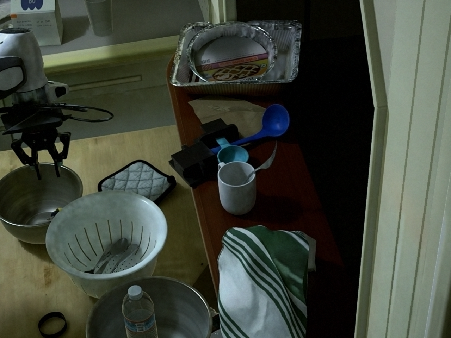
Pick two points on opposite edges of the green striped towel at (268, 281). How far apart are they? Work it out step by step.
Actual size: about 17.3 cm
Edges: (219, 281), (307, 281)
Size in pixels = 307 - 219 = 88 px
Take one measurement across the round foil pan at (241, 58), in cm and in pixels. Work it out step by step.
Actual size: about 23.5 cm
Edges: (186, 52), (277, 50)
Size in pixels = sqrt((277 - 186)^2 + (52 - 50)^2) = 91 px
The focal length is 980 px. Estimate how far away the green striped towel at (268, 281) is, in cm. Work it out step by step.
Distance from the camera = focal length * actual size / size in pixels = 980 * 17.3 / 88 = 192.7 cm
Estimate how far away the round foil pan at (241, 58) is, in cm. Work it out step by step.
Distance from the camera = focal length * actual size / size in pixels = 980 * 23.5 / 91 = 253.1 cm
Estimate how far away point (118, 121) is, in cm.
312.1
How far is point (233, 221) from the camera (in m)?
2.142
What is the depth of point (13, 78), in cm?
206.1
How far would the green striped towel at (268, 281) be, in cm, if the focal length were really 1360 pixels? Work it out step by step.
Distance from the camera = focal length * actual size / size in pixels = 1360 * 17.3 / 88 = 267.4 cm
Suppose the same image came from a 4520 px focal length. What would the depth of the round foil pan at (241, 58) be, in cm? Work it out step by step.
Distance from the camera = focal length * actual size / size in pixels = 4520 * 23.5 / 91 = 1167.3 cm
